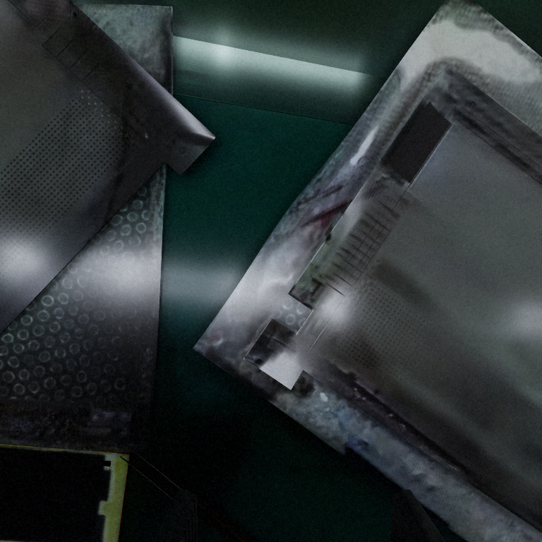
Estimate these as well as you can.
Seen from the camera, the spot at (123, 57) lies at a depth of 20.4cm.
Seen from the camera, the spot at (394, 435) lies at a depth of 20.7cm.
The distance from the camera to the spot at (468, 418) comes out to 20.7cm.
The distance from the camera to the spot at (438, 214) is 20.6cm.
